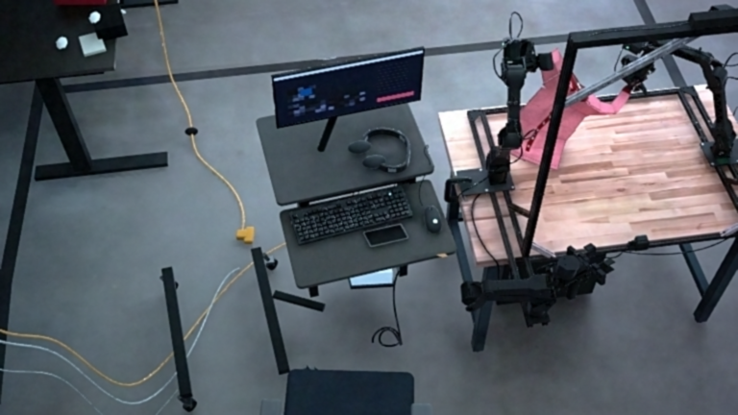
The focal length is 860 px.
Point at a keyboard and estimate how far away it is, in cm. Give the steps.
Position in the image: (321, 221)
Opposite edges: (293, 229), (407, 201)
Apparent size = sqrt((407 - 293)^2 + (229 - 201)^2) = 117 px
Real size: about 43.9 cm
Distance = focal length * real size / apparent size = 860 * 43.9 / 117 = 322.7 cm
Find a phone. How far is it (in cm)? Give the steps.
Position in the image: (371, 238)
Opposite edges: (366, 240), (405, 231)
Apparent size = sqrt((405 - 366)^2 + (240 - 231)^2) = 40 px
Real size: about 14.9 cm
Distance = focal length * real size / apparent size = 860 * 14.9 / 40 = 320.4 cm
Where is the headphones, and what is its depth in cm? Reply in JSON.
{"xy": [357, 147], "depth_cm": 328.0}
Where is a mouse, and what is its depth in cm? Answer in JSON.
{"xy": [430, 224], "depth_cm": 317.4}
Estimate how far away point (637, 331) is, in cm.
393.4
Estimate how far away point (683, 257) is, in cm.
417.9
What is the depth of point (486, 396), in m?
3.748
